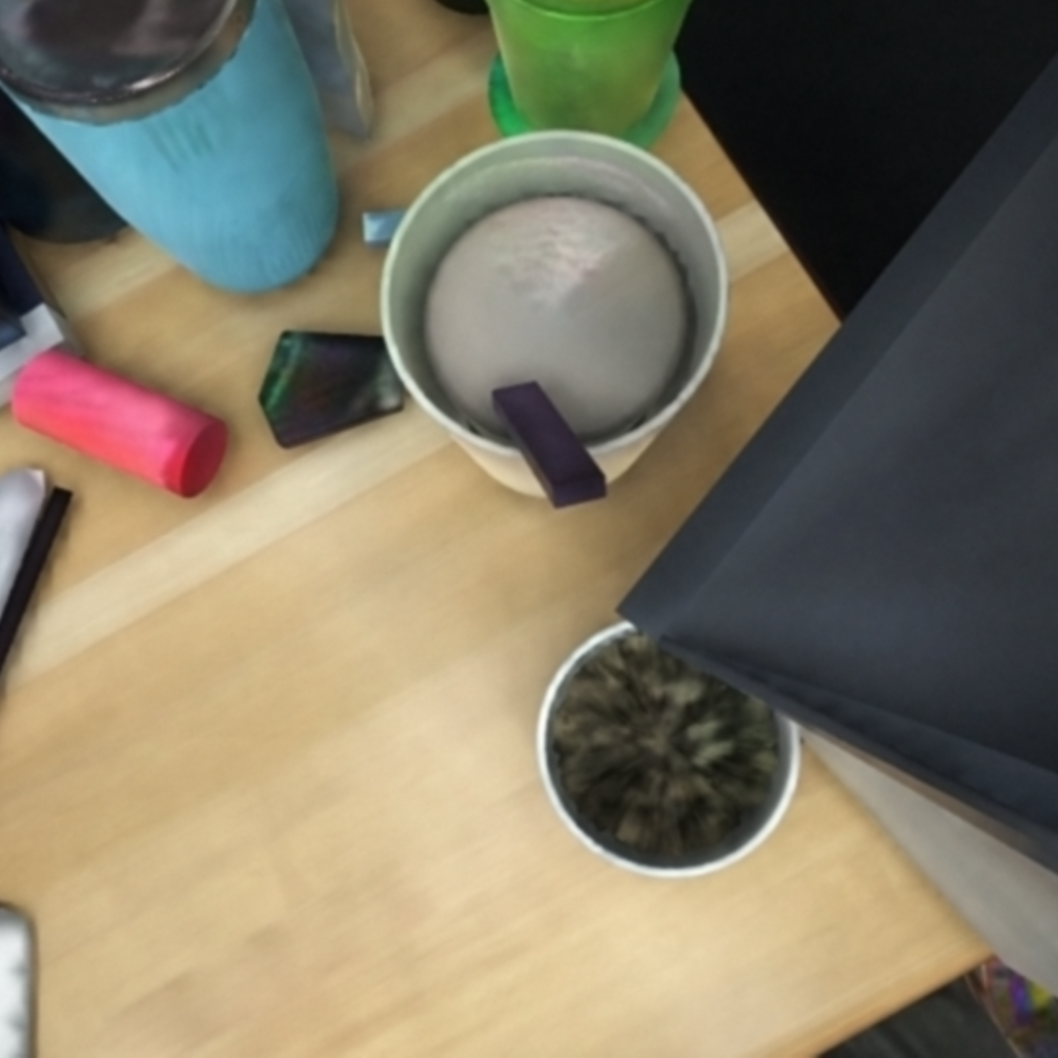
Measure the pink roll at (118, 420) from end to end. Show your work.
Real span ≈ 8.7 cm
Endpoints: (18, 376), (220, 466)
Apparent span = √((220 - 18)² + (466 - 376)²) = 221 px
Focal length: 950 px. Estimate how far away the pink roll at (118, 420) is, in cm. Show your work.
Depth = focal length × real span / apparent span = 950 × 8.7 / 221 = 37.4 cm
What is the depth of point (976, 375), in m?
0.220
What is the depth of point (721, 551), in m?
0.218
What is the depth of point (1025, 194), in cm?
22.7
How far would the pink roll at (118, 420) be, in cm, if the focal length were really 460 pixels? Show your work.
Depth = focal length × real span / apparent span = 460 × 8.7 / 221 = 18.1 cm
